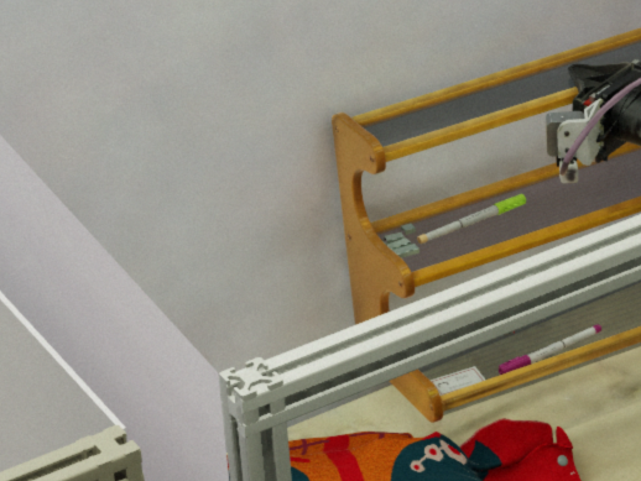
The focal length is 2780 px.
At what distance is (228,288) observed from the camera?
308.5 cm

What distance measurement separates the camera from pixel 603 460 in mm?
3141

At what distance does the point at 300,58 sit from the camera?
9.812 feet

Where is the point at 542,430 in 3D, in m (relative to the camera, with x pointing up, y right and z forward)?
(-0.213, 0.248, 3.119)

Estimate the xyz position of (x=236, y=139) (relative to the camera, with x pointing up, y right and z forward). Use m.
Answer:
(0.109, -0.090, 2.995)

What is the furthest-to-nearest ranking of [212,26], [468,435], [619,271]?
[468,435] > [212,26] > [619,271]

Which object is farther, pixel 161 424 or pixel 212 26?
pixel 212 26

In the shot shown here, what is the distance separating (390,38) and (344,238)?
24.4 centimetres

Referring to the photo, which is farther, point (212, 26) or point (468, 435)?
point (468, 435)

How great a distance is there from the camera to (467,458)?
10.025 feet

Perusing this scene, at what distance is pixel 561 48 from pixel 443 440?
1.579 ft

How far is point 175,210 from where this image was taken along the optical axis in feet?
9.826

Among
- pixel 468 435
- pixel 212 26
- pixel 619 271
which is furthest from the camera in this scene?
pixel 468 435

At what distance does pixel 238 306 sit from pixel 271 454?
1361 millimetres

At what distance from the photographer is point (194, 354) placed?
1750 millimetres

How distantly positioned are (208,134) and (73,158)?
0.530 ft

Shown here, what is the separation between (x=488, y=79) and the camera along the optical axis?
308.4 cm

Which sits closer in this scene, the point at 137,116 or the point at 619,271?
the point at 619,271

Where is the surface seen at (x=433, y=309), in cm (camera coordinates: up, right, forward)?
(-4.4, 7.2, 178.0)

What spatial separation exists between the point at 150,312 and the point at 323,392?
5.50 inches

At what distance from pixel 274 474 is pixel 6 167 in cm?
36.6

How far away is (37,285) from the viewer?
2.012 meters

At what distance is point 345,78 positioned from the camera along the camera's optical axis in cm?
303.7
